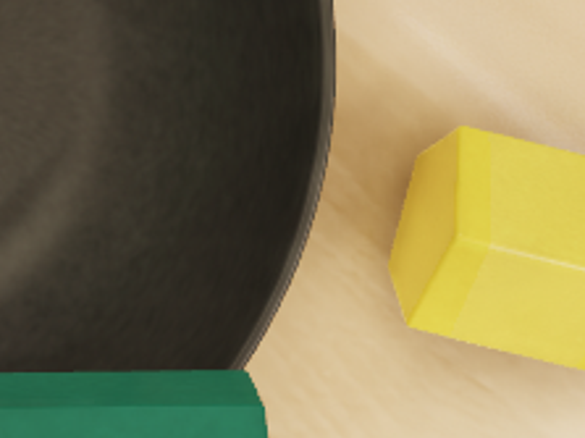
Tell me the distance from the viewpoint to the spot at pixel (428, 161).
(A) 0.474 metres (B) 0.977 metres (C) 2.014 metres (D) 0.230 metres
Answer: (D) 0.230 metres
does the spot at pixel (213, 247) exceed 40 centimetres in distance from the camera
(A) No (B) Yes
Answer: (A) No
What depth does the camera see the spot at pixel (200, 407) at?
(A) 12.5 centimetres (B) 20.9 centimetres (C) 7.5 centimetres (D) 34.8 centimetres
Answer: (A) 12.5 centimetres
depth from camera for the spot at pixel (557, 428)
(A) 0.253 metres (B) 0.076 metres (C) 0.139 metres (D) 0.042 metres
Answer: (A) 0.253 metres
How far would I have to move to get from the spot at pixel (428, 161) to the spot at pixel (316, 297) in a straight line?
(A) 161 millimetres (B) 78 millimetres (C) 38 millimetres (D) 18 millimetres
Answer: (C) 38 millimetres
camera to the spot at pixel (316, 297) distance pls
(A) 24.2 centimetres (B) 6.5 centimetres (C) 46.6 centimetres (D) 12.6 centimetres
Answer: (A) 24.2 centimetres
